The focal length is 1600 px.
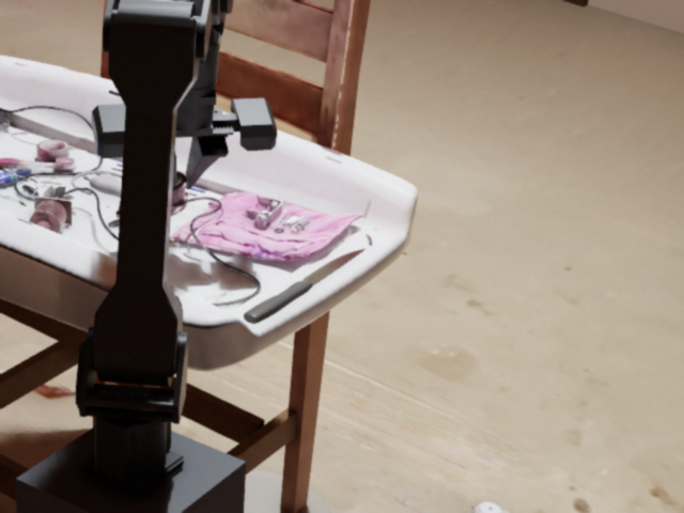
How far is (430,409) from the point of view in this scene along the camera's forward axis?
253.8 centimetres

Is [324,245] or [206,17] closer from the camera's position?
[206,17]

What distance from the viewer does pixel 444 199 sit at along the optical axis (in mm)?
3211

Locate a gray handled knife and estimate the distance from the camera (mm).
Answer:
(326, 269), 1686 mm

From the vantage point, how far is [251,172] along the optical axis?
1.89 metres

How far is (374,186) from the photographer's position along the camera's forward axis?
1819mm

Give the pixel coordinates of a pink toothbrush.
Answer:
(68, 165)

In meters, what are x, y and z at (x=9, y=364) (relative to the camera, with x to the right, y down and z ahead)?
(-0.522, 0.170, 2.506)

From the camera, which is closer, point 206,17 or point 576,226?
point 206,17

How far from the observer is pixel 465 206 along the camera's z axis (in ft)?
10.47

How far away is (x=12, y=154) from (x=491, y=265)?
123.9 centimetres

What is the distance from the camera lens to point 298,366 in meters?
2.07

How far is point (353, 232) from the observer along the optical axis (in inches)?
70.55

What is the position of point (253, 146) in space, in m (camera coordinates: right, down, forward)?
(-0.092, -0.114, 1.666)

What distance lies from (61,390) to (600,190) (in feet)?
4.42

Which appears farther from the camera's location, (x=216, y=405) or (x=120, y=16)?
(x=216, y=405)

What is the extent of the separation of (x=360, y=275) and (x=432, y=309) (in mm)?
1126

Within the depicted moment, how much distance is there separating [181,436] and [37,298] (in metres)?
0.28

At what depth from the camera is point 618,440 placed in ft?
8.28
